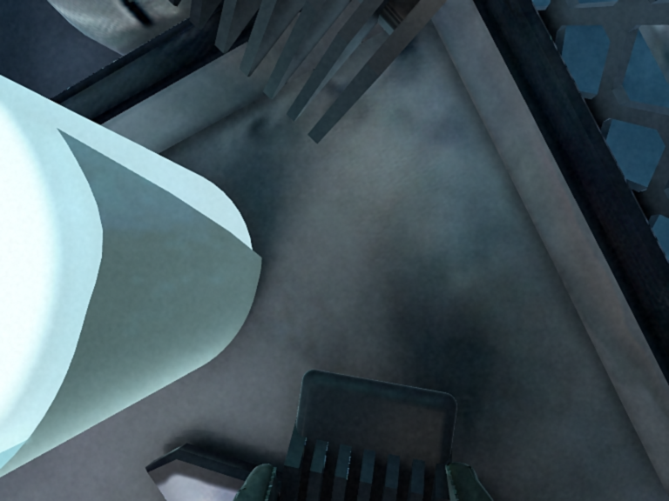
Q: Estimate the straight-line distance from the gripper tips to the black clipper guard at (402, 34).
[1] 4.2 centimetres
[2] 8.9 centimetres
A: [2]
